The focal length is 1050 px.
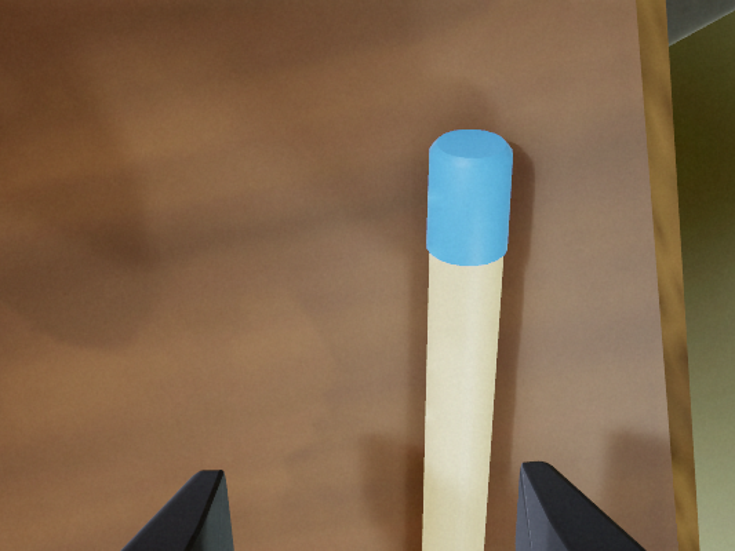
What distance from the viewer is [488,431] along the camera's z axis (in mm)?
140

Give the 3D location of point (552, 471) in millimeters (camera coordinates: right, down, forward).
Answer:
(19, 20, 108)

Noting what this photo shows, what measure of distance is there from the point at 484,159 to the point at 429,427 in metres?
0.04

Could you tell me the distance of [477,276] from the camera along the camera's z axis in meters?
0.12

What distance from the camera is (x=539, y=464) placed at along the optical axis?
0.11 metres

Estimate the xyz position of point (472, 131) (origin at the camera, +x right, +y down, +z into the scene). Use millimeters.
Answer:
(12, -17, 123)

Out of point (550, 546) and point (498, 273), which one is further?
point (498, 273)

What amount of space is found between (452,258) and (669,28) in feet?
2.05

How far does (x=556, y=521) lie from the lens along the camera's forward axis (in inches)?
3.73

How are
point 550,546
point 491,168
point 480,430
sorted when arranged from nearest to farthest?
1. point 550,546
2. point 491,168
3. point 480,430

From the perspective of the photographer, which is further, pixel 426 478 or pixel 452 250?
pixel 426 478

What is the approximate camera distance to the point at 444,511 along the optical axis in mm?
145

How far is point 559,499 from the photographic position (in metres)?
0.10

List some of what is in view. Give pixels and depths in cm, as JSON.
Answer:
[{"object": "blue capped beige pen", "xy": [458, 211], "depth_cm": 12.0}]

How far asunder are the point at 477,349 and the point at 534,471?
0.082 feet

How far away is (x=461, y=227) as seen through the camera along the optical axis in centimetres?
12.1

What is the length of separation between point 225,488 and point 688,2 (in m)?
0.65

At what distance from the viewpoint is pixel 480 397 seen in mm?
135
